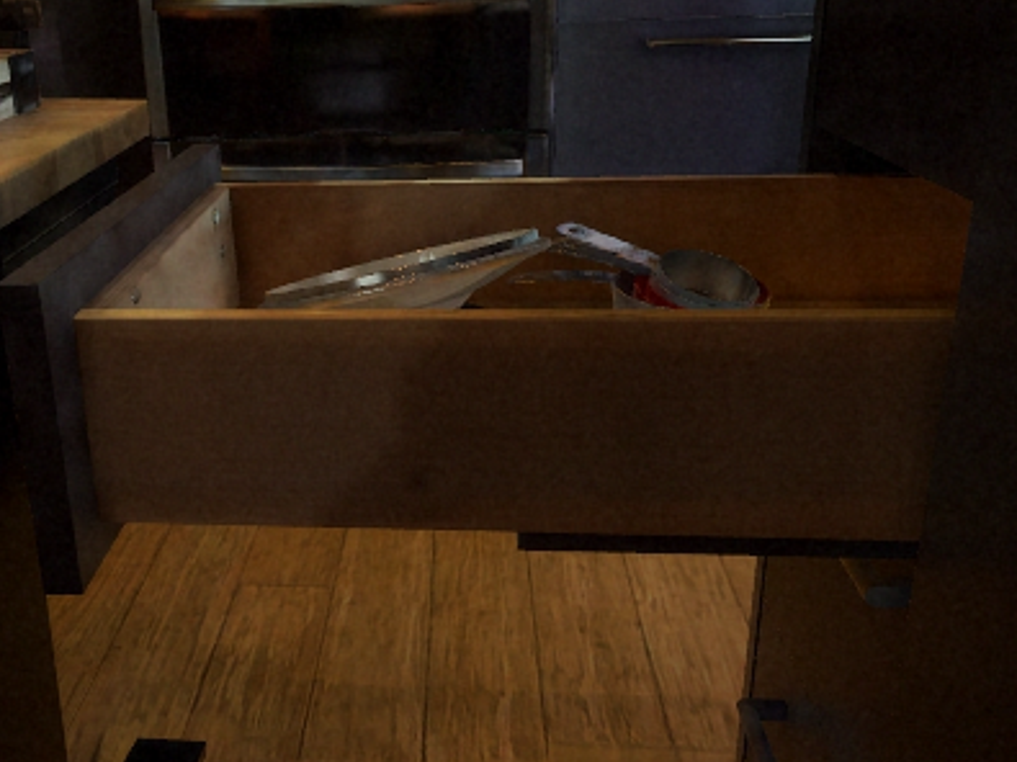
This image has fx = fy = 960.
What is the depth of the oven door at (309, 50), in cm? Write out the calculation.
Physical size ≈ 73.0 cm
Edge pixels: (144, 54), (550, 45)
Size in pixels = √((550 - 144)² + (54 - 45)²) = 406 px
Distance from the camera = focal length × physical size / size in pixels = 960 × 73.0 / 406 = 172.6 cm
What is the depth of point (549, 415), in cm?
42.2
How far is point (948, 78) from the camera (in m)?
0.473
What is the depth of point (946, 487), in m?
0.371
